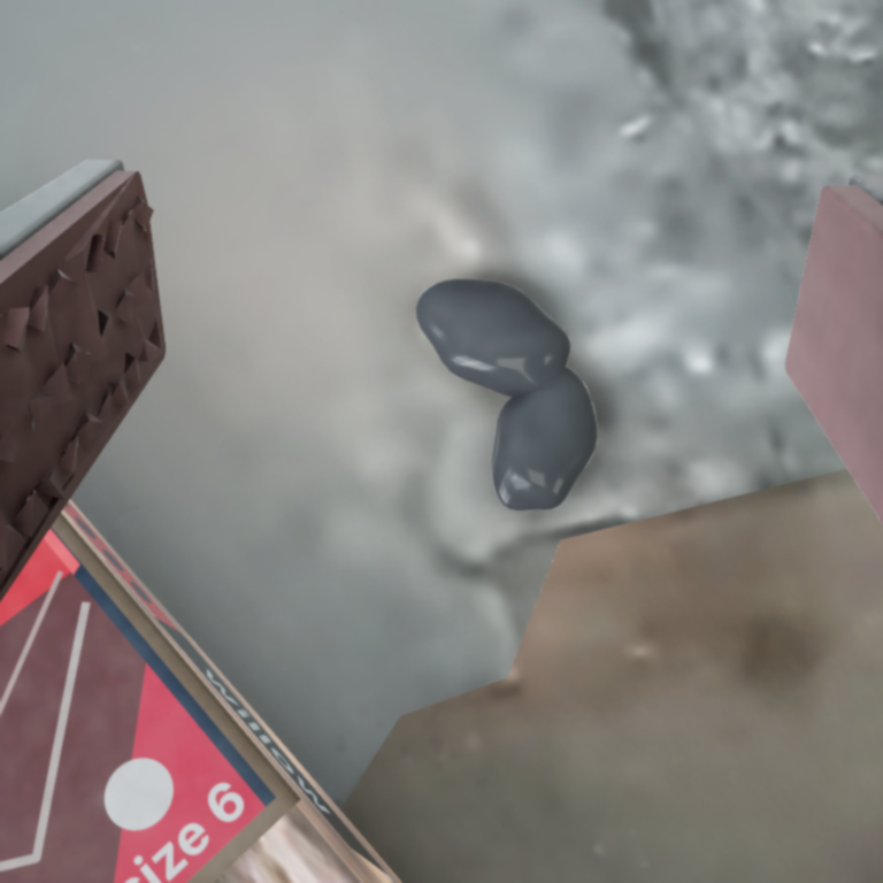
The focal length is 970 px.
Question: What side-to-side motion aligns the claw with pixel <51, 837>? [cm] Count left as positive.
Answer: 11

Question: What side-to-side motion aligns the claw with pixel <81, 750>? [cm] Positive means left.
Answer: 11

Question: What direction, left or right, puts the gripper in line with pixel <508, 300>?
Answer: right

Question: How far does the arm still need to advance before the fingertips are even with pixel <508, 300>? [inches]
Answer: 9

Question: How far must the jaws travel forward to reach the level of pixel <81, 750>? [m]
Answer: 0.09

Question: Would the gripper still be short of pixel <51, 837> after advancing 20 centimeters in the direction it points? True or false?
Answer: false

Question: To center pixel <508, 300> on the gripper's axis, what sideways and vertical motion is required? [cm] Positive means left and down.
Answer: [-1, 9]

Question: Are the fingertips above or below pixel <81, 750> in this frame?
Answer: above

